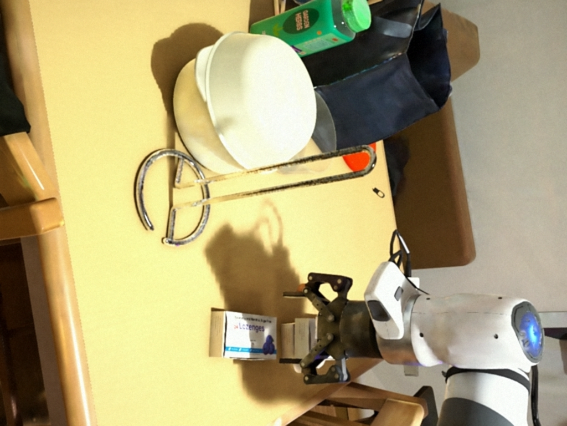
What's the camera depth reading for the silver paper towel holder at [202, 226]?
0.88 m
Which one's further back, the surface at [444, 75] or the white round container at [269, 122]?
The surface at [444, 75]
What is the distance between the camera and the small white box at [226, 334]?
0.86 m
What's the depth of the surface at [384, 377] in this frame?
2.46 m
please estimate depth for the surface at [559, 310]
1.94 m
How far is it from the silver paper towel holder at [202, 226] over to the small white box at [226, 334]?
0.16 m
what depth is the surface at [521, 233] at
1.99 m
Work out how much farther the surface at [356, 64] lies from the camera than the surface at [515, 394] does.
0.32 m
